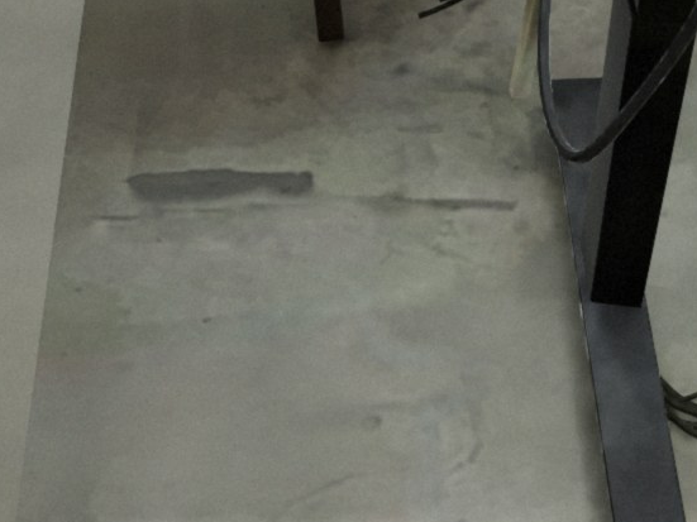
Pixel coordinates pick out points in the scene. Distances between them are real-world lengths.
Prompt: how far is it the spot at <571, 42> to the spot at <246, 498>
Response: Approx. 0.75 metres.

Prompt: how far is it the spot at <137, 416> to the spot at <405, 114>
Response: Approx. 0.51 metres.

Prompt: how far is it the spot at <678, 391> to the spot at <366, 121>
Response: Approx. 0.51 metres.

